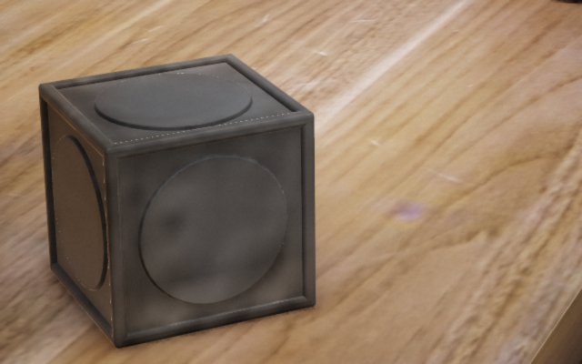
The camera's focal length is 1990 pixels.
Give the depth of the surface at [324, 116] relative to the camera. Answer in m. Answer in a sentence. That's 0.652 m.
Find the depth of the dark grey block at pixel [127, 156]. Answer in m. Tell me briefly. About 0.481 m from the camera.
Work out how far the surface at [356, 20] is from the dark grey block at pixel [127, 156]. Answer in m. Tell me briefly. Somewhere around 0.277 m.
Answer this for the image: the surface at [356, 20] closer to the camera than the surface at [396, 232]? (yes/no) No.
how about the surface at [410, 279], is it farther than 0.2 m from the camera
(yes/no) Yes.
Relative to the camera, is the surface at [23, 130] farther off than the surface at [379, 248]? (yes/no) Yes.
I'm checking: the surface at [118, 269] further than 0.89 m from the camera? (yes/no) No.
